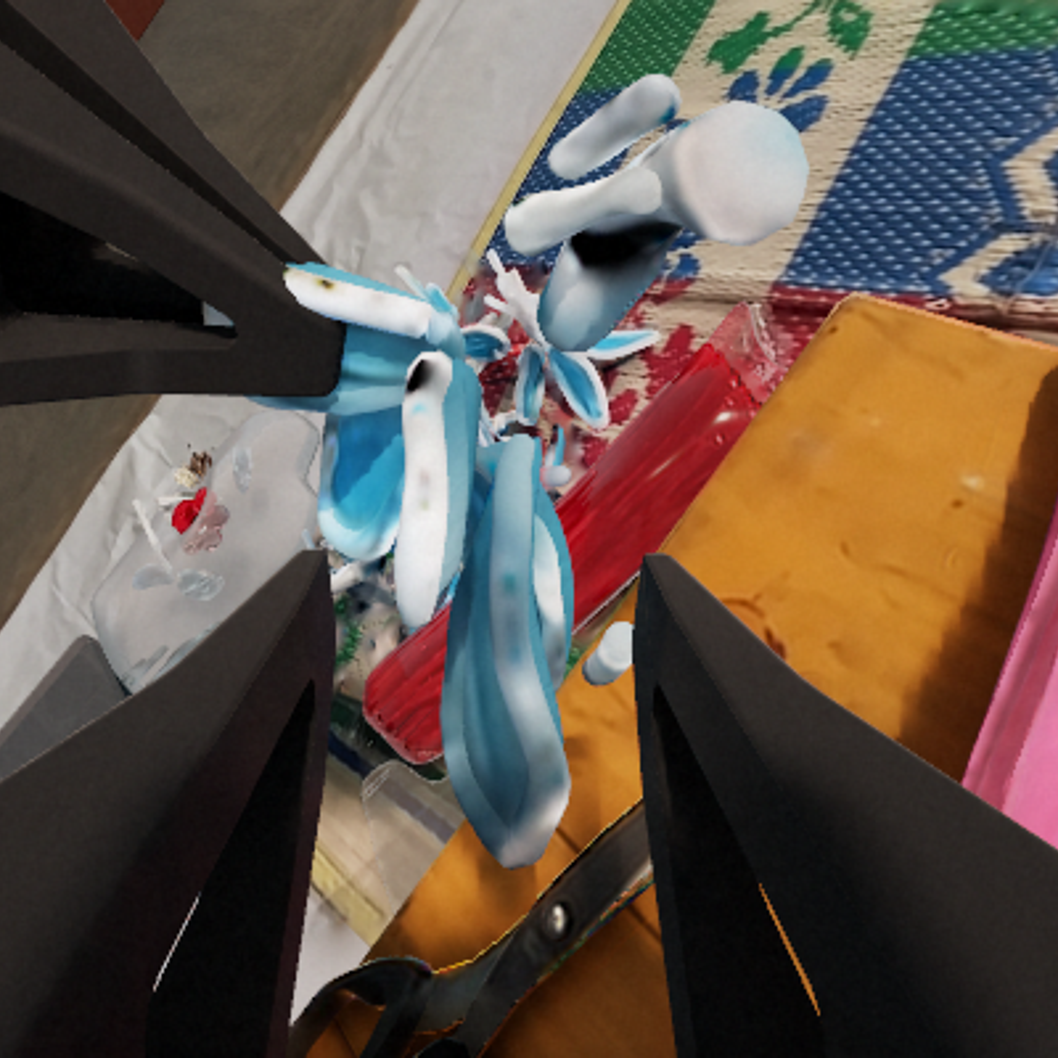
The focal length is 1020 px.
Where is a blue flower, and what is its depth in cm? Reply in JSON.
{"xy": [411, 490], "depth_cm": 11.3}
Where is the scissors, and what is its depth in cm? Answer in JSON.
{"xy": [519, 972], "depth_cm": 21.5}
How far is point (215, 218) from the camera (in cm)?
14.2
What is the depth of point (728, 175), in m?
0.110
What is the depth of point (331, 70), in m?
1.217
